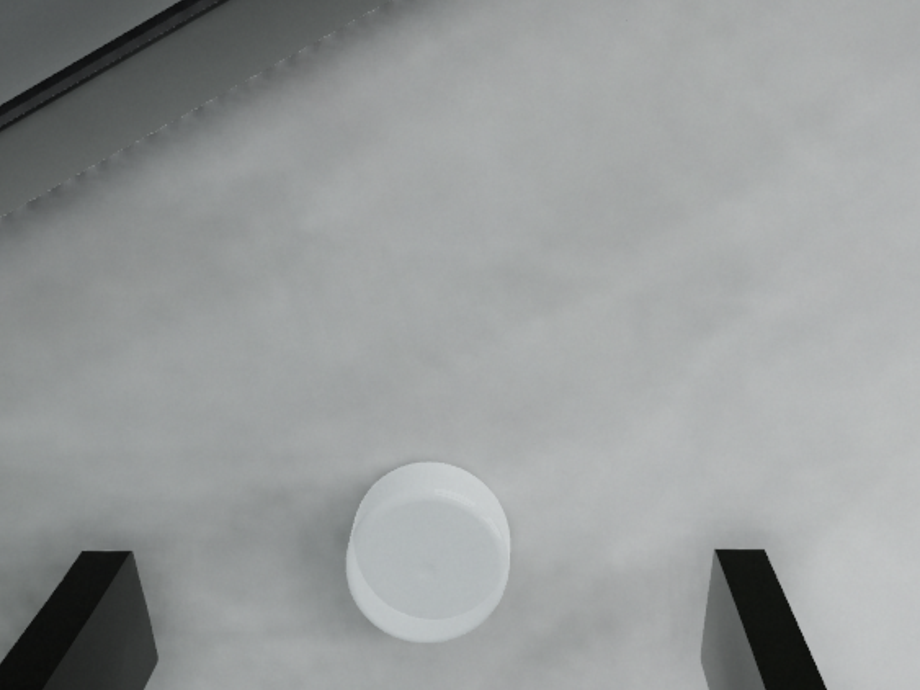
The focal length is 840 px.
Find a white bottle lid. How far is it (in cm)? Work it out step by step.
Pixel: (453, 520)
Endpoints: (428, 463), (428, 642)
Apparent size = 642 - 463 = 179 px
Real size ≈ 2.9 cm
Depth = focal length · real size / apparent size = 840 · 2.9 / 179 = 13.6 cm
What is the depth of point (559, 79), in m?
0.115
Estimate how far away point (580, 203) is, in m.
0.121
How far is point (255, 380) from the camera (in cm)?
13.0
